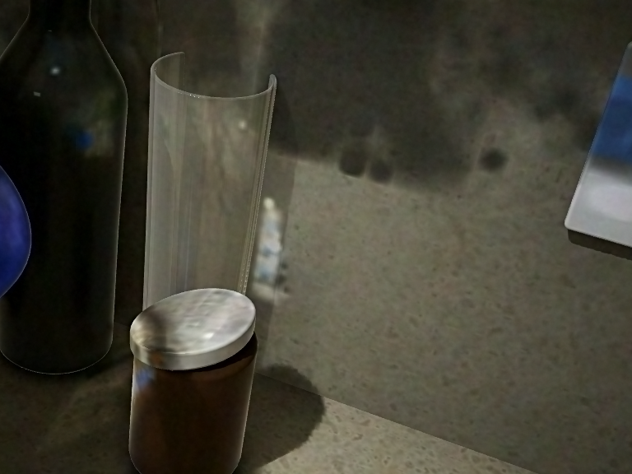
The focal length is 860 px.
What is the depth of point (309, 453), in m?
0.501
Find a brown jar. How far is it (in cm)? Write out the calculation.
Location: (208, 408)
Edge pixels: (132, 380), (252, 381)
Size in pixels = sqrt((252 - 132)^2 + (381 - 380)^2) = 120 px
Real size ≈ 6.2 cm
Depth = focal length * real size / size in pixels = 860 * 6.2 / 120 = 44.4 cm
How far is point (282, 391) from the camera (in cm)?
54.3
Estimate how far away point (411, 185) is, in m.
0.457
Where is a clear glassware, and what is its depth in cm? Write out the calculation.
Location: (198, 182)
Edge pixels: (147, 180), (262, 184)
Size in pixels = sqrt((262 - 147)^2 + (184 - 180)^2) = 115 px
Real size ≈ 6.2 cm
Depth = focal length * real size / size in pixels = 860 * 6.2 / 115 = 46.4 cm
